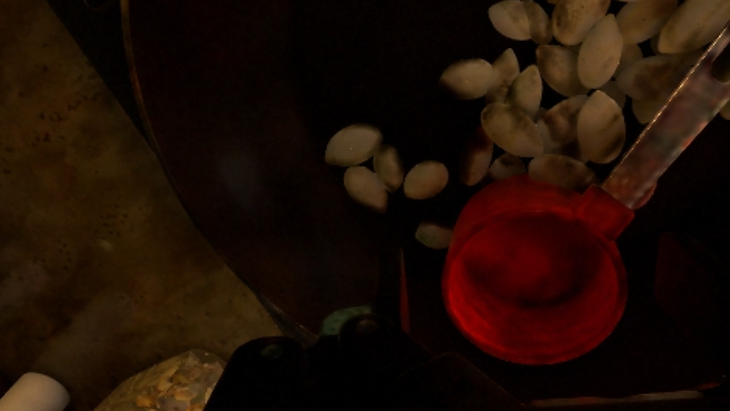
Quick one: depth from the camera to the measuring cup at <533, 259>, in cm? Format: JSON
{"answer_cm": 18.6}

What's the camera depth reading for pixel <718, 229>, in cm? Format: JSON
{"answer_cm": 16.5}

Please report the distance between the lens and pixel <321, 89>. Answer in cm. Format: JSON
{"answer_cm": 17.9}

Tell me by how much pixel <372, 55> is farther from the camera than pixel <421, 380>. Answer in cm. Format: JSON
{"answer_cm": 7.9}

